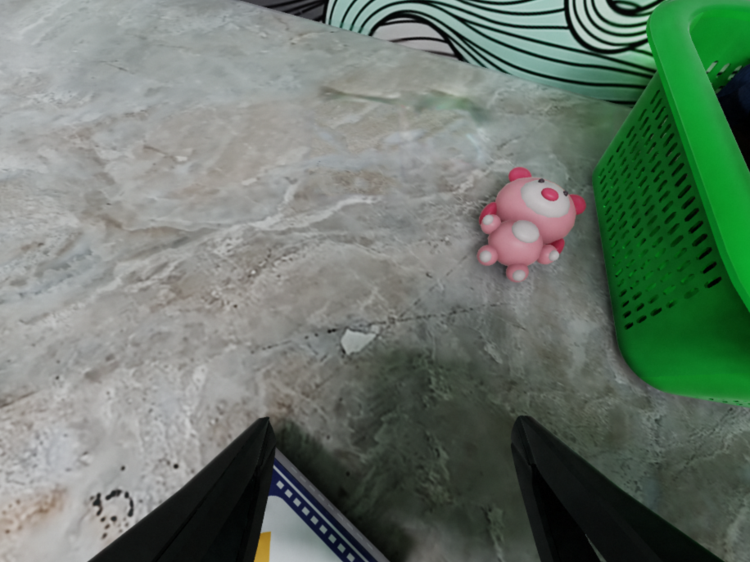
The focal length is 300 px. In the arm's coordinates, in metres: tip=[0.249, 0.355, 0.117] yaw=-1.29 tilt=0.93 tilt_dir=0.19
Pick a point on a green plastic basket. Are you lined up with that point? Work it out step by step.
Green plastic basket: pixel (738, 319)
Spot straight below the gripper: (377, 433)
Offset right in the picture ~ 0.140 m
Offset up in the picture ~ 0.043 m
Picture right, in the arm's axes = (cos(yaw), sin(yaw)) = (cos(-1.29), sin(-1.29)) = (0.277, -0.961)
Picture up, in the arm's axes = (-sin(yaw), cos(yaw)) = (0.961, 0.277)
Move = offset right * picture right + offset up * picture up = 0.140 * (0.277, -0.961) + 0.043 * (0.961, 0.277) = (0.080, -0.123) m
Goal = tip + move = (0.249, 0.355) + (0.080, -0.123) = (0.329, 0.232) m
Distance to move = sqrt(0.080**2 + (-0.123)**2) = 0.147 m
Lined up (within 0.02 m)? 0.147 >= 0.02, so no
